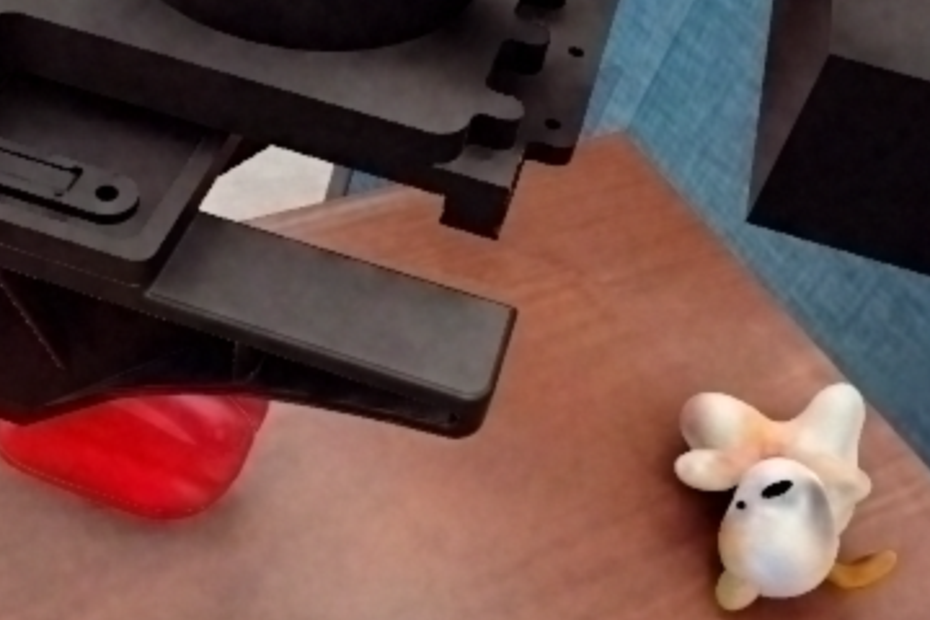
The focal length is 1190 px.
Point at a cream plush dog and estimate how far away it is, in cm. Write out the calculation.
Location: (773, 471)
Edge pixels: (765, 418), (802, 593)
Apparent size = √((802 − 765)² + (593 − 418)²) = 179 px
Physical size ≈ 5.1 cm
Distance from the camera = focal length × physical size / apparent size = 1190 × 5.1 / 179 = 33.9 cm
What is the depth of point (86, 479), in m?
0.275
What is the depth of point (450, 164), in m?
0.166
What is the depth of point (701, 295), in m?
0.400
